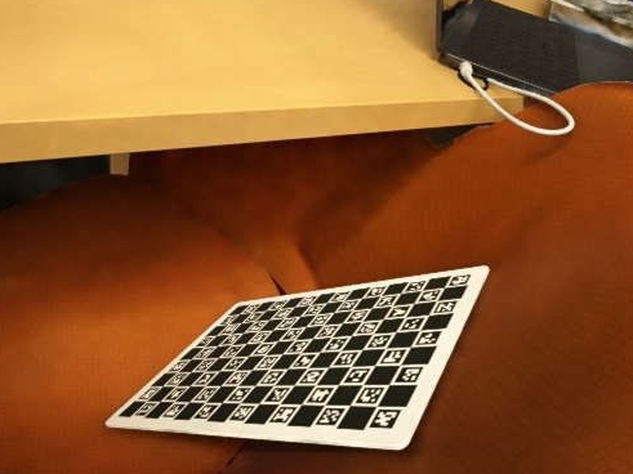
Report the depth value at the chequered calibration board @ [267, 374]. 42.4 cm
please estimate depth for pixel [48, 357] 50.4 cm
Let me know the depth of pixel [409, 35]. 55.3 cm
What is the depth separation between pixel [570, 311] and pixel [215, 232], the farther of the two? 41.6 cm
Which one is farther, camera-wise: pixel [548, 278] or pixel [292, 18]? Pixel [292, 18]
